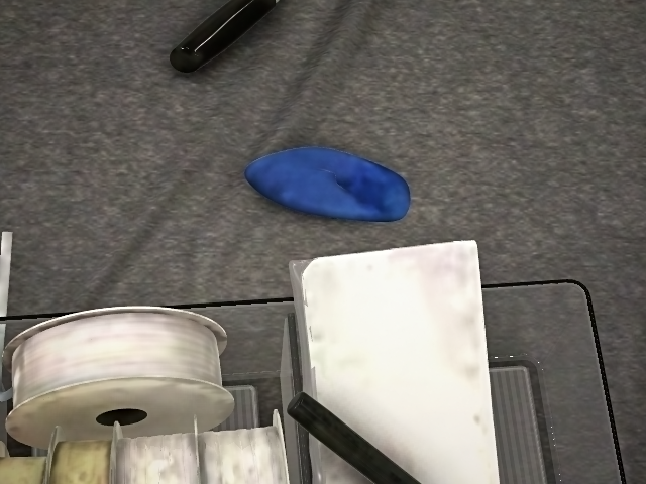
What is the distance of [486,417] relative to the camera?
499 millimetres

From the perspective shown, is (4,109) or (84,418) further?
(4,109)

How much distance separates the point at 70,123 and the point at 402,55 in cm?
14.9

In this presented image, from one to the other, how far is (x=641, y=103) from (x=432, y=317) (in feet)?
0.582

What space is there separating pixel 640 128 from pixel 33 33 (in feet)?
0.885

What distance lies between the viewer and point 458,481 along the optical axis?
499 mm

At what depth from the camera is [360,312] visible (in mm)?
491

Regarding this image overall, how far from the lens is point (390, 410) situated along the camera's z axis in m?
0.494

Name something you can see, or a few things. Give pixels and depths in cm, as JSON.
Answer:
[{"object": "black pen", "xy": [312, 422], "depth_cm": 47.0}]

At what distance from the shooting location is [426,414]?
0.496 metres

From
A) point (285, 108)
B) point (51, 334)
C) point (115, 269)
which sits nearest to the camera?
point (51, 334)

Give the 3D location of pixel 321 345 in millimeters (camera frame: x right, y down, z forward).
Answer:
(-1, 37, 490)

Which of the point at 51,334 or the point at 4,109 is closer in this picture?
the point at 51,334

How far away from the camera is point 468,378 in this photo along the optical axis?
1.631 feet

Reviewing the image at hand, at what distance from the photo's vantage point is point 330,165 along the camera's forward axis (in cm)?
57.9

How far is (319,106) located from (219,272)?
8.9 cm

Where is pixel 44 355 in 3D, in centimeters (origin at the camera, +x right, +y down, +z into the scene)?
(-9.5, 3.9, 47.0)

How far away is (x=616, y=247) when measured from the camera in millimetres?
577
